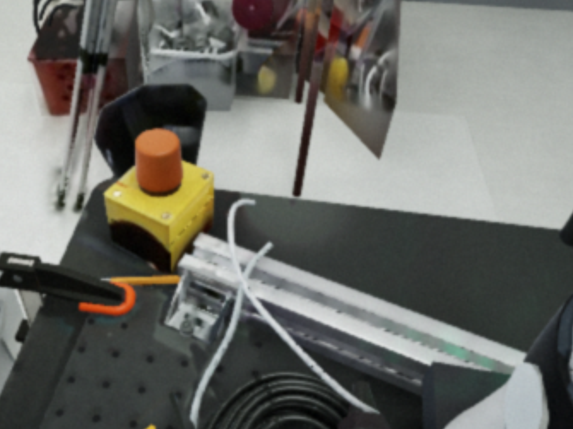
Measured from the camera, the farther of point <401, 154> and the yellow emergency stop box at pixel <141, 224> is point <401, 154>.
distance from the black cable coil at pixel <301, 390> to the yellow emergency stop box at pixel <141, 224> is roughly 185 mm
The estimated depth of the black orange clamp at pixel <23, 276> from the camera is 416 mm.
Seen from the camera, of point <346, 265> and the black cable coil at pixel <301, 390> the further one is point <346, 265>.
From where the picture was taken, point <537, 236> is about 574 mm away.
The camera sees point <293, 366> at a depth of 425 mm.
